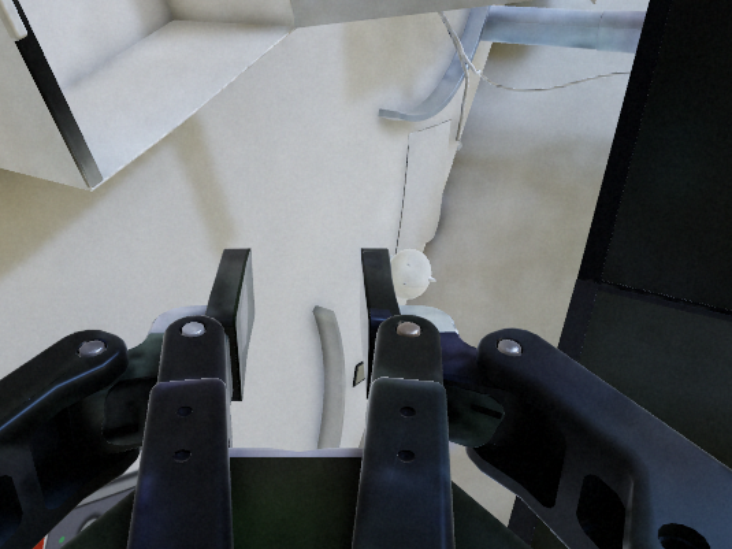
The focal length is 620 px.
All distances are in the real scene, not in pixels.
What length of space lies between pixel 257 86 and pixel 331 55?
9.7 centimetres

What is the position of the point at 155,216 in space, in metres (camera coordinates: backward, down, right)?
(-0.335, -0.032, -0.118)

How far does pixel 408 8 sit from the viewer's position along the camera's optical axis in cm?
27.4

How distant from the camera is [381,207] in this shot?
61.3 centimetres

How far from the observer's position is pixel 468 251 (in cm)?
76.7

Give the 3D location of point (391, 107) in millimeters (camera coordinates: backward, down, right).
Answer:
(-582, -160, 24)

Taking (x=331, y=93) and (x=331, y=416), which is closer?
(x=331, y=93)

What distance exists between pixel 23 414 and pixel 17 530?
20 millimetres

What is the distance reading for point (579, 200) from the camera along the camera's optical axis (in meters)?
0.74

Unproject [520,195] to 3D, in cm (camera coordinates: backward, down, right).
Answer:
(-76.7, -9.9, 18.8)

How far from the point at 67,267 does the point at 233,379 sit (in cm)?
19.5

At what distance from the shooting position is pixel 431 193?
0.73m

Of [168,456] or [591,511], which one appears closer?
[168,456]

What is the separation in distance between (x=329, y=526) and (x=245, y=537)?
1.1 centimetres

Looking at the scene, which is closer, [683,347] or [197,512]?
[197,512]

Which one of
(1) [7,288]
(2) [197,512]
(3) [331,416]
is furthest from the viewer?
(3) [331,416]

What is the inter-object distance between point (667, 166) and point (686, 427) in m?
0.21

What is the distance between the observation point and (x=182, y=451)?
3.35 inches

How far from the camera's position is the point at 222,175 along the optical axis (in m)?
0.38

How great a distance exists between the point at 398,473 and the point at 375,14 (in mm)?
241

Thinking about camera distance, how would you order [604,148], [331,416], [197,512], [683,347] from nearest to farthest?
1. [197,512]
2. [683,347]
3. [331,416]
4. [604,148]

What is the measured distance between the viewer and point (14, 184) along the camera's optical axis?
0.832 feet

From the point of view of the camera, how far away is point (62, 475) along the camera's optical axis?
115mm
